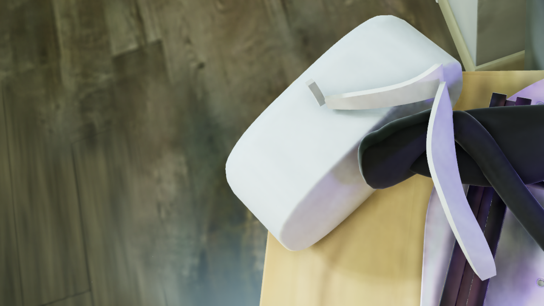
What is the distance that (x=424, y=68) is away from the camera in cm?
43.3

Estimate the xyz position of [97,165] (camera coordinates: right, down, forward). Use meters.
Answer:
(-0.451, 0.032, 1.819)

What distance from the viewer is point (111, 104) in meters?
1.872

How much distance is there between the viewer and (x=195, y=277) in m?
1.647

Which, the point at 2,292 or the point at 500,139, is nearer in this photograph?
the point at 500,139

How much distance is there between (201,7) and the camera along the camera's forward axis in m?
1.905

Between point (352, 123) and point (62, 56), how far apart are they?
1.684m

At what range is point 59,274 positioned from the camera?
1740 mm

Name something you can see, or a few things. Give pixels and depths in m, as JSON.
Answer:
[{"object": "white headset", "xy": [345, 128], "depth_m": 0.428}]

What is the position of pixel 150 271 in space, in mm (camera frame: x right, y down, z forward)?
(-290, 283, 1681)

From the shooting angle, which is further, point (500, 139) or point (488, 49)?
point (488, 49)

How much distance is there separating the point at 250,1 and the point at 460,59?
569 mm

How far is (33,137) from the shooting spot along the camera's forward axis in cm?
190.0

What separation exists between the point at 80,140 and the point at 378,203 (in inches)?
58.24

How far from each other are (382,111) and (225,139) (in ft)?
4.386

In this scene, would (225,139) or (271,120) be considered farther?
(225,139)

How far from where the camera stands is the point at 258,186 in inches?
17.36

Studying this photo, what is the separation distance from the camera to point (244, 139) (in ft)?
1.486
